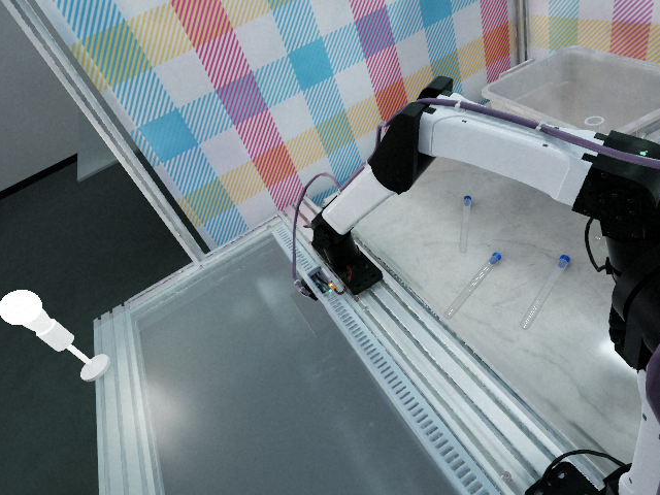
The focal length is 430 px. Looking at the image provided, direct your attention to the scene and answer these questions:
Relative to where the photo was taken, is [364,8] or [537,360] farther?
[364,8]

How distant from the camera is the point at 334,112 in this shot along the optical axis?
42.08 inches

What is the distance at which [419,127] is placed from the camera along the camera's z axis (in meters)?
0.485

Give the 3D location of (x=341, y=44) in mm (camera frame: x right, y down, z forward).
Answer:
(28, -465, 994)

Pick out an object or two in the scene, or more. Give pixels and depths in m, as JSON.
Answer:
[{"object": "clear test tube", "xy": [482, 273], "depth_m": 0.745}]

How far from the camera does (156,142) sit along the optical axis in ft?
3.059

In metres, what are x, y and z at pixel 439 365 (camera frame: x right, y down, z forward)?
(0.172, 0.184, 0.672)

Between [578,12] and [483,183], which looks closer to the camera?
[483,183]

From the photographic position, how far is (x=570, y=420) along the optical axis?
54.4 centimetres

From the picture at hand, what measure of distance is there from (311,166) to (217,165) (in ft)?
0.784

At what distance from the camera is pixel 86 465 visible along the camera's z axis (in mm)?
1707

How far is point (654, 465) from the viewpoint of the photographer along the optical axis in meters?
0.253

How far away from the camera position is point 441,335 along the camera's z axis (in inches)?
27.56

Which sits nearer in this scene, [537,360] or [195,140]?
[537,360]

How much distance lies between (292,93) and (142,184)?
1.272ft

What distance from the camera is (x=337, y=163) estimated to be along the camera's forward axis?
1143mm

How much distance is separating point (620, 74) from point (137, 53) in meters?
0.929

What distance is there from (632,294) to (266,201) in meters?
0.964
